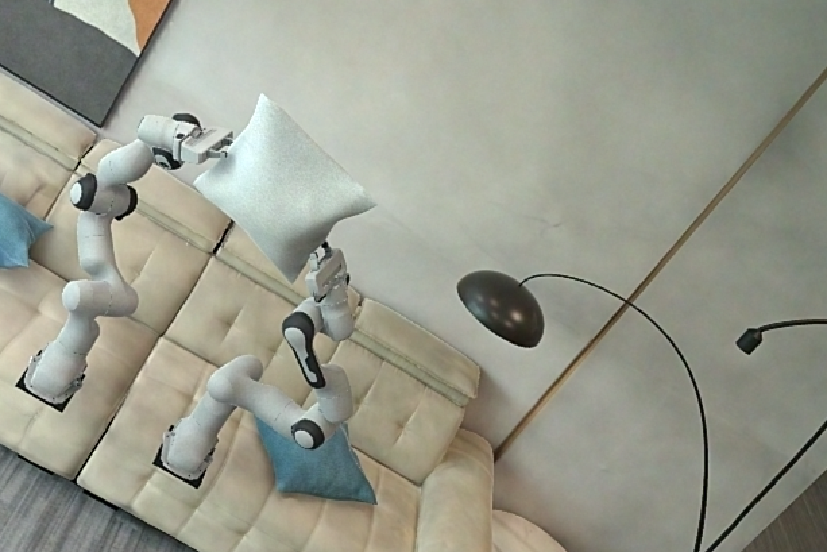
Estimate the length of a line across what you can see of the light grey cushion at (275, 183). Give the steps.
Physical size: about 37.2 cm
Endpoints: (234, 141), (327, 236)
Size in the image = sqrt((327 - 234)^2 + (236 - 141)^2) = 133 px
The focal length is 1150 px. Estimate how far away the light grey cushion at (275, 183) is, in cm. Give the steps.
Distance = focal length * physical size / size in the image = 1150 * 37.2 / 133 = 321.7 cm
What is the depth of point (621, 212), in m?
4.50
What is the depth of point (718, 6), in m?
4.12
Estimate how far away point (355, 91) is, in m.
4.36
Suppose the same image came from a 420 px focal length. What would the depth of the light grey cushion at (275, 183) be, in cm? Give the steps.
Distance = focal length * physical size / size in the image = 420 * 37.2 / 133 = 117.5 cm
